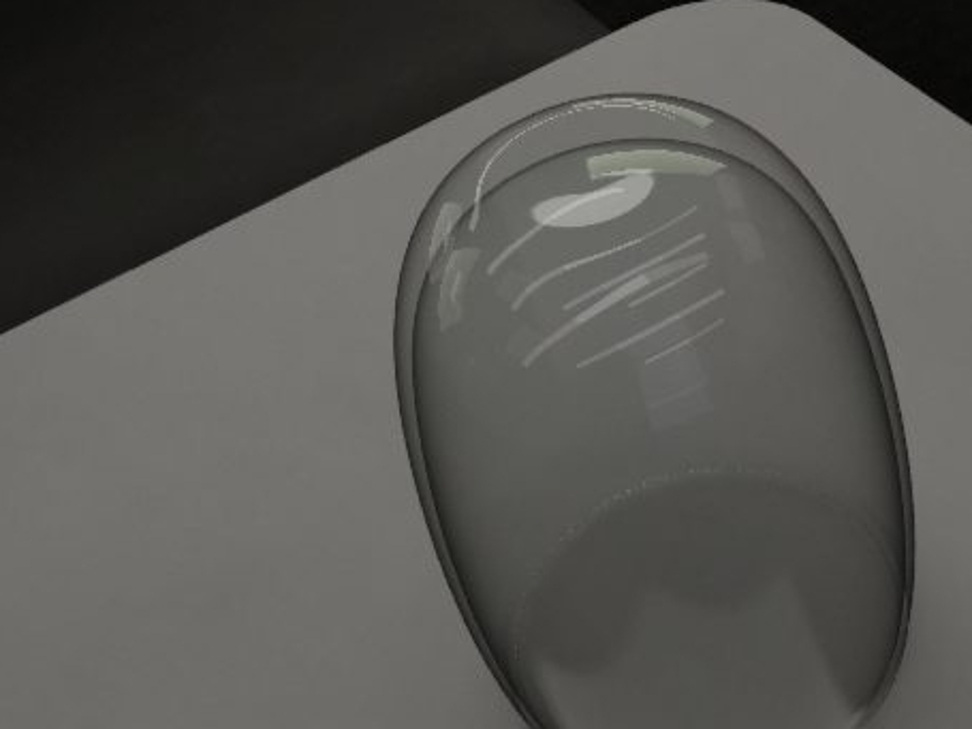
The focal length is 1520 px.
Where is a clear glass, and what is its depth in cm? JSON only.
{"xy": [712, 364], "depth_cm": 21.9}
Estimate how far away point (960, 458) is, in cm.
32.7
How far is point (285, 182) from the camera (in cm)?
78.9
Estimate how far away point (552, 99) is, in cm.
46.4
